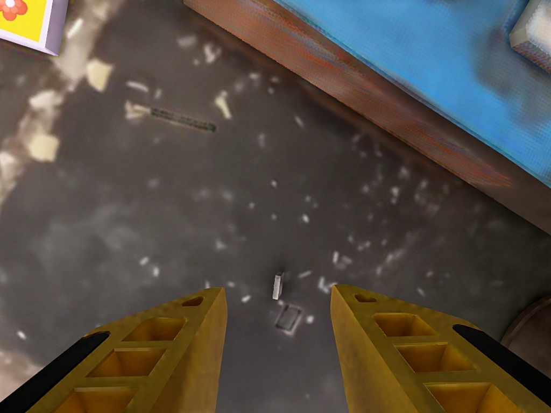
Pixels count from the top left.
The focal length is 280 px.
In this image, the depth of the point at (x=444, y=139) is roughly 0.122 m.
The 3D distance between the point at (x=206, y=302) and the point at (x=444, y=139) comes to 0.118 m.
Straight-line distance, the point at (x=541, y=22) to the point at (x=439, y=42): 0.030 m.
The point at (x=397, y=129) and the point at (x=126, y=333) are 0.137 m apart.
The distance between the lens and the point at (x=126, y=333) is 0.063 m.
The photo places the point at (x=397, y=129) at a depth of 0.136 m.
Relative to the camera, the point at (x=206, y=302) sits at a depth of 0.078 m.
